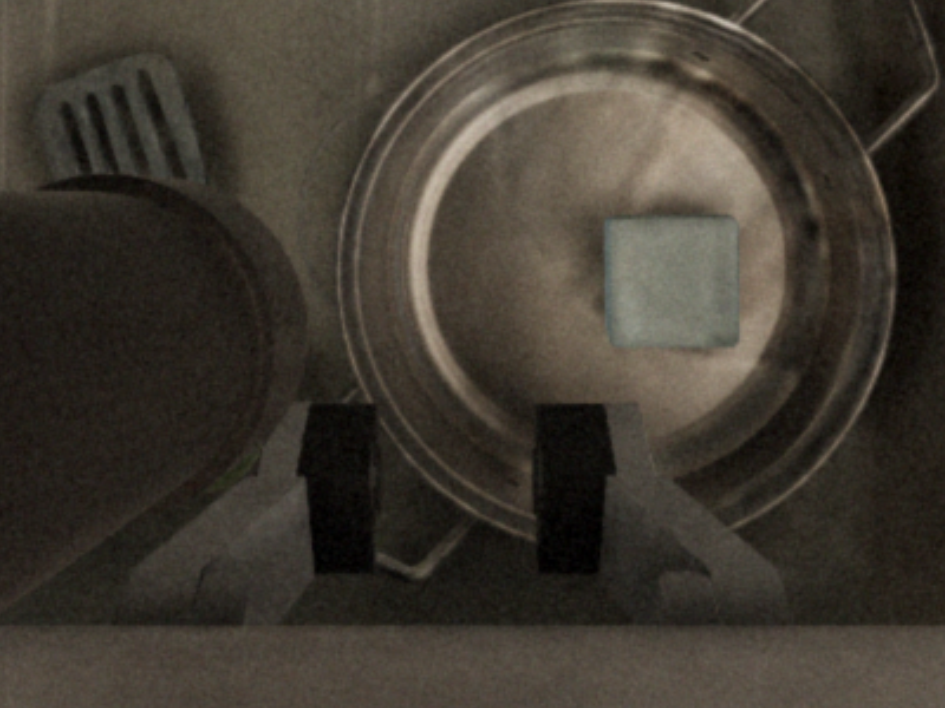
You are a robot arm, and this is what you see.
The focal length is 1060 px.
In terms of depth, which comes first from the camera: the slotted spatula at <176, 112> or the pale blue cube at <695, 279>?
The pale blue cube.
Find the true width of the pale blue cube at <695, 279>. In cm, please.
2.4 centimetres.
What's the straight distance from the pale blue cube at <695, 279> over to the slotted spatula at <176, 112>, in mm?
112 millimetres.
